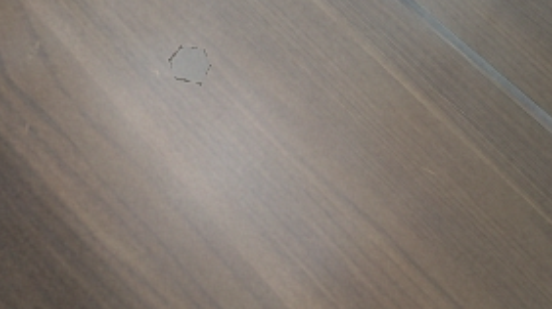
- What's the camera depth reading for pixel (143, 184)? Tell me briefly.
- Pixel (143, 184) lies at roughly 24.1 cm from the camera.
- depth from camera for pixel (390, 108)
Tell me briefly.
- Pixel (390, 108) appears at a camera distance of 36.3 cm.
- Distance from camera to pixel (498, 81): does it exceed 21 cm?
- yes
